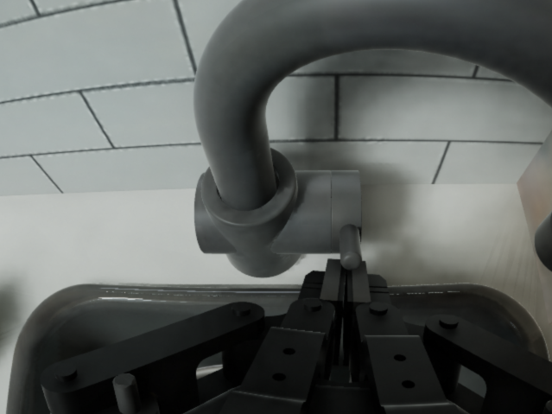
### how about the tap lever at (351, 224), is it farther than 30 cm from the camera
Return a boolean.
false

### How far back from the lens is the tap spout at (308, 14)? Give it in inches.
2.8 in

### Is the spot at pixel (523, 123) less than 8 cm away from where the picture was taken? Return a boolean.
false

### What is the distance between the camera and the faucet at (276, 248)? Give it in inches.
6.5 in

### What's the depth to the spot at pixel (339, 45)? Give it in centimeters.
7.6 cm

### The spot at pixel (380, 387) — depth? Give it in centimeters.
7.2 cm

